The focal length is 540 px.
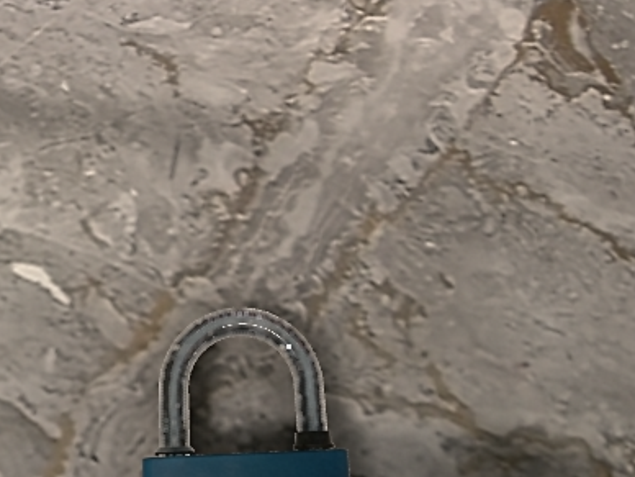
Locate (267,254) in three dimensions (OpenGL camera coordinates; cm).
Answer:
(-1.2, -0.4, -11.9)

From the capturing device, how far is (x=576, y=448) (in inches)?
4.50

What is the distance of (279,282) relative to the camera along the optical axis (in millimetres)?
117

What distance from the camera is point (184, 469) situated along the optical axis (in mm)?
84

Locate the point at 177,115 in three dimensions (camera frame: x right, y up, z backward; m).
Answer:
(-0.034, 0.028, -0.129)

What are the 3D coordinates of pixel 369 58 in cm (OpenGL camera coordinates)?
(1.1, 4.2, -14.4)

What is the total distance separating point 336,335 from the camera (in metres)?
0.114

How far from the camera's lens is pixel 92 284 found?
109mm

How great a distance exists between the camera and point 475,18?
15.5 centimetres

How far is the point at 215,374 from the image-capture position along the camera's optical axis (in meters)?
0.106

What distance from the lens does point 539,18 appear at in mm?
158

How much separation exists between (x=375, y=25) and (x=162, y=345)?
96 millimetres

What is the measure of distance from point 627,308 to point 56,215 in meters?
0.127

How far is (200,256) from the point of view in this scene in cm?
11.6

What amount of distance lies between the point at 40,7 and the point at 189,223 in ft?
0.224
